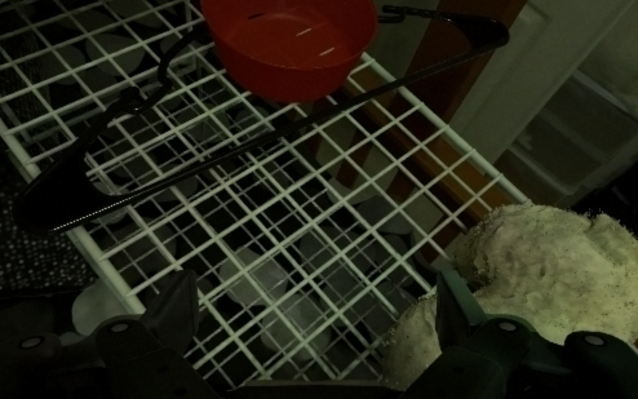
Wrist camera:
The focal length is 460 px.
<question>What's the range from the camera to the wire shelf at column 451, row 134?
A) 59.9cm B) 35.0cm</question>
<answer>B</answer>
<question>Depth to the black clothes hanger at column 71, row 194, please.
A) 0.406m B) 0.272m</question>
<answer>B</answer>
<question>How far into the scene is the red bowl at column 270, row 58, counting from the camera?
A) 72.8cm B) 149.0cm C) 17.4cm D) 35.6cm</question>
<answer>D</answer>
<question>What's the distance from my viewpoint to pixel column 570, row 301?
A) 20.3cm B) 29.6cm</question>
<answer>A</answer>
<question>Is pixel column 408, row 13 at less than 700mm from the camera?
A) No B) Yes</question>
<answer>B</answer>
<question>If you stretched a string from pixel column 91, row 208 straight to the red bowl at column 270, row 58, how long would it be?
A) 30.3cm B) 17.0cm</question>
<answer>B</answer>
